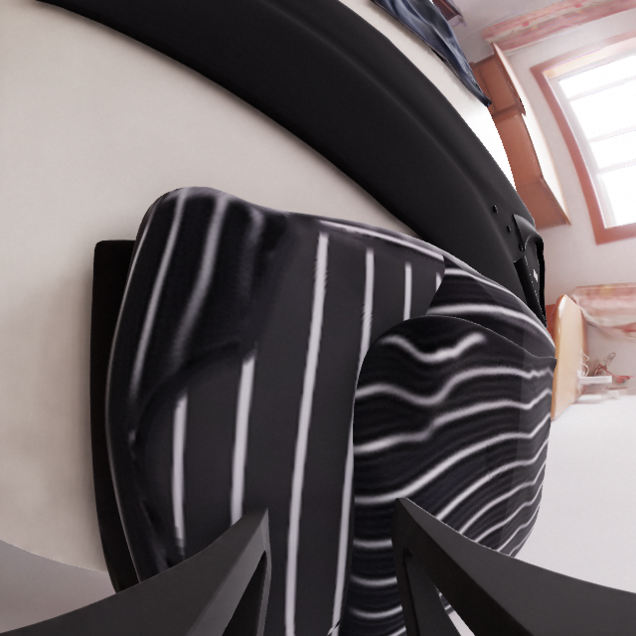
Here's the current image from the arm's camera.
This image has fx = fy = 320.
Q: Tell me whether the crumpled navy blue garment at 410,10 is closer to the camera than the surface at 110,482. Reply YES or NO.
A: NO
Q: Tell me the distance from the viewpoint to the surface at 291,22. I need it in mm. Answer in a sentence.
A: I'd estimate 169 millimetres.
Q: how far away is the surface at 276,385 from the camera in this shot
I need it in mm. Answer in a sentence.
A: That's 77 millimetres.
Q: Measure how far the surface at 117,279 and the surface at 110,482 are from each other. I need it in mm. Tell me briefly.
A: approx 72 millimetres
Q: I'm checking: the surface at 117,279 further than 57 millimetres from the camera? Reply YES or NO.
A: YES
Q: Compute the depth of the surface at 119,540 in camera coordinates. I need it in mm. Tell me briefly.
A: Somewhere near 81 millimetres.
